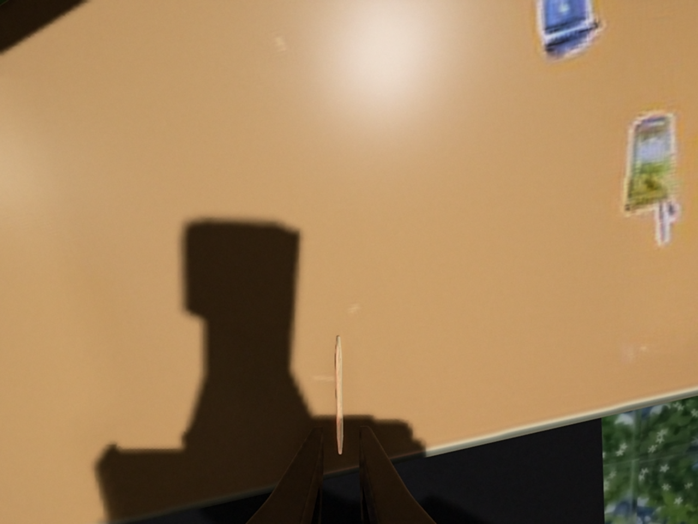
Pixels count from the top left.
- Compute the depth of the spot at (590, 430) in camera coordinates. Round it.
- 28 centimeters
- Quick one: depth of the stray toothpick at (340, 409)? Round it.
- 9 centimeters
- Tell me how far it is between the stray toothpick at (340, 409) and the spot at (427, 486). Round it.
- 27 centimeters
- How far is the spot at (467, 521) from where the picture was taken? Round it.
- 30 centimeters
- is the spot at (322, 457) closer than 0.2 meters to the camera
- yes
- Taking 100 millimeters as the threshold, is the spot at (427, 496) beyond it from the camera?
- yes
